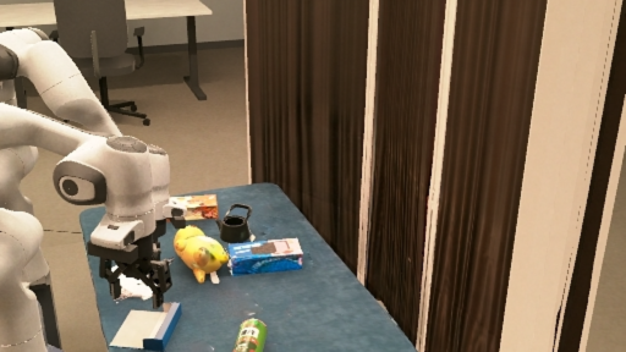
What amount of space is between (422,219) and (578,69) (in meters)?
1.19

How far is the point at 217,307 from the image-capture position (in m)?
1.94

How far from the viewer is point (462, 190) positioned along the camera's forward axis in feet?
6.89

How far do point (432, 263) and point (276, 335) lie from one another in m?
0.67

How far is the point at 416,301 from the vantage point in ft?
8.01

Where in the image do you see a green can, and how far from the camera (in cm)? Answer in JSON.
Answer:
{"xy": [252, 342], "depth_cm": 169.5}

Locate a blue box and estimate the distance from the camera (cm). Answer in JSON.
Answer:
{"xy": [152, 336], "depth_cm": 181.4}

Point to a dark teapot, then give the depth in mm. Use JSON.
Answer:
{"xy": [239, 227], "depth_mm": 2257}

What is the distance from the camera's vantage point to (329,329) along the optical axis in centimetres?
185.7

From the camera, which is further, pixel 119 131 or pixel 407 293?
pixel 407 293

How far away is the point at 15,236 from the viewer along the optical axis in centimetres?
150.1

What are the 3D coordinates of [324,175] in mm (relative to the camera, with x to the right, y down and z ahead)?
(44, -2, 2716)

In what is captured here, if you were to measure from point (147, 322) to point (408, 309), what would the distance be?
1009 millimetres

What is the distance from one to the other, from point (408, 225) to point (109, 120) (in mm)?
1070

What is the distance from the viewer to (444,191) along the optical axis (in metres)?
2.17

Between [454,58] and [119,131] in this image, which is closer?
[119,131]

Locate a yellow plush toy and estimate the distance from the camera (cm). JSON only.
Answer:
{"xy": [202, 252], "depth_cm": 201.6}

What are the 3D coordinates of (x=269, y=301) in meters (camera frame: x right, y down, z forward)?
(-0.118, 0.341, 1.972)

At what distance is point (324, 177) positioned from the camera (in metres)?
2.72

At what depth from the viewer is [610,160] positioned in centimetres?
171.3

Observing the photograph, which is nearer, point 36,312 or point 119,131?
point 36,312
